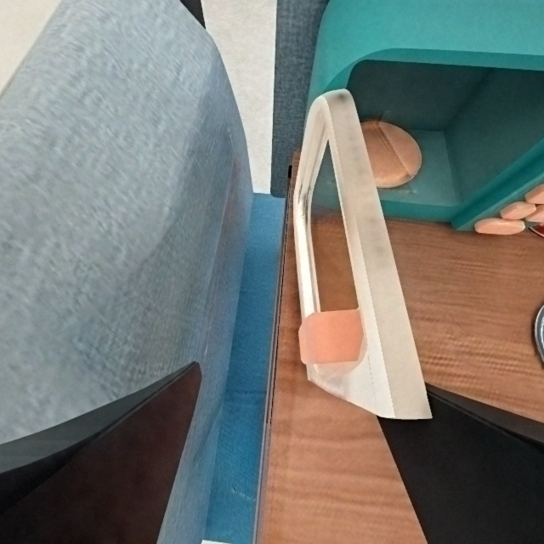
fingertips → the spot at 182,152	7.7 inches
distance, fingertips to the spot at 194,523	13.3 inches
